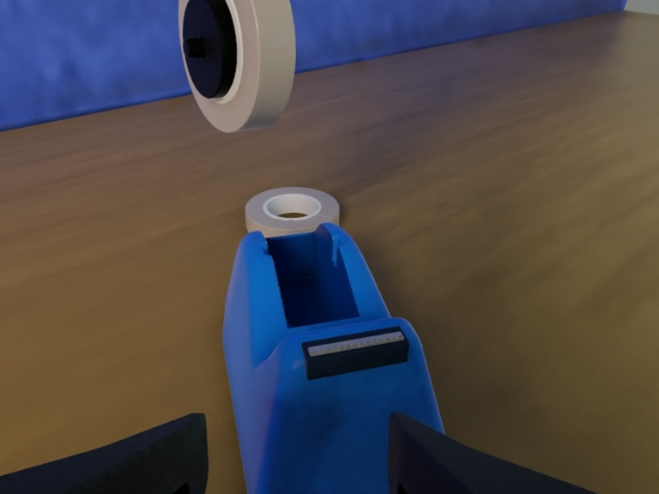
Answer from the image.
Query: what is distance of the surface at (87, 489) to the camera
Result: The depth is 6.0 centimetres.
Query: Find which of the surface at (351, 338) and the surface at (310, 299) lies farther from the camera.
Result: The farther one is the surface at (310, 299).
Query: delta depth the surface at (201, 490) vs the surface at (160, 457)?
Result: The surface at (201, 490) is farther by 2.4 centimetres.
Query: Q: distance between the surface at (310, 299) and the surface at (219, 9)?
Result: The distance is about 12.0 centimetres.
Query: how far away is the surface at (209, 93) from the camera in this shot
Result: Depth: 13.9 centimetres.
